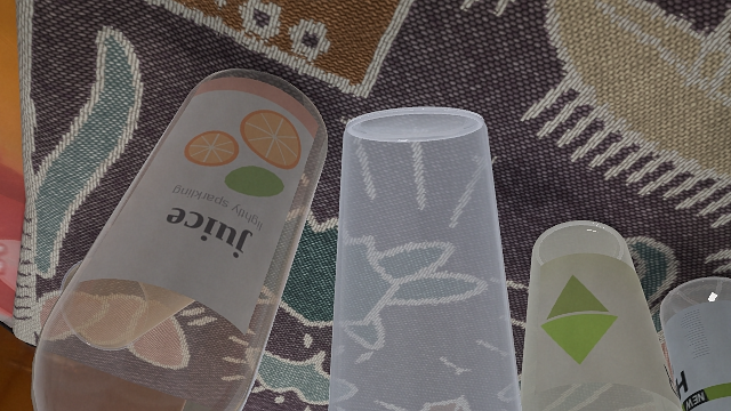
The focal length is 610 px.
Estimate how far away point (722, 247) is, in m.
0.357
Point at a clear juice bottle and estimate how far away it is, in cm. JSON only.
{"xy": [230, 252], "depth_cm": 23.9}
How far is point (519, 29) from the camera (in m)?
0.281
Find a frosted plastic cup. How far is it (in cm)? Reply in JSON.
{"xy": [407, 162], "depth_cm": 18.5}
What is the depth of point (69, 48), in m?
0.319
